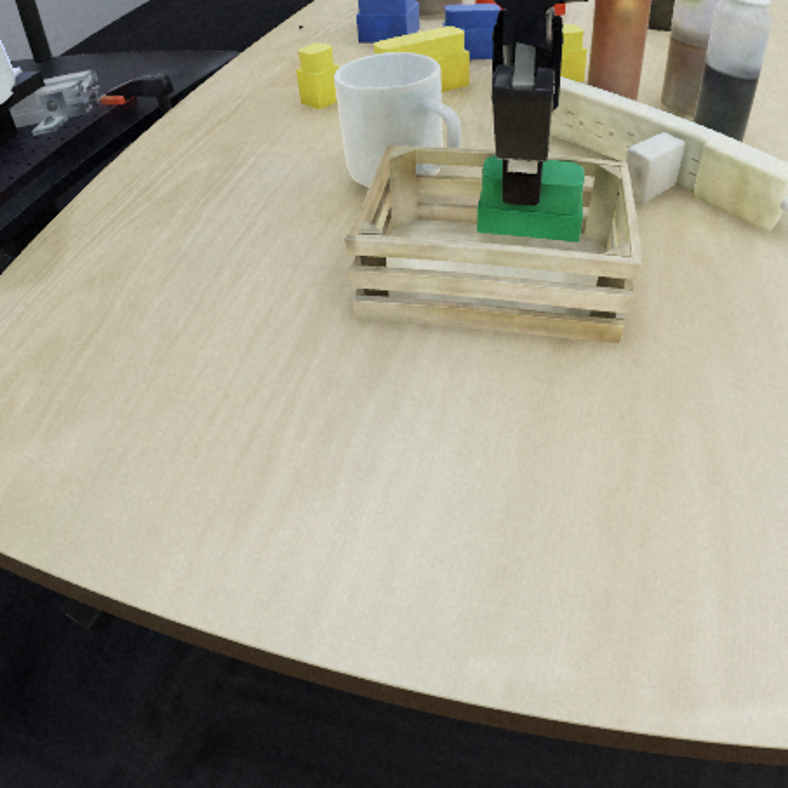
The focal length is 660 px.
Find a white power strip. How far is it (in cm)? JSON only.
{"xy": [710, 153], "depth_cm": 43.9}
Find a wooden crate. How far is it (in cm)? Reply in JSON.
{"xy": [416, 284], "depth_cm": 36.3}
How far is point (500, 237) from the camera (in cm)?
43.5
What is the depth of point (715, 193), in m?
0.458
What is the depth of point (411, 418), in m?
0.343
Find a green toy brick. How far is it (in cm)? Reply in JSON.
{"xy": [567, 207], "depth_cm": 36.8}
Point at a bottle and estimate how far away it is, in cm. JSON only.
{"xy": [741, 39], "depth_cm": 41.6}
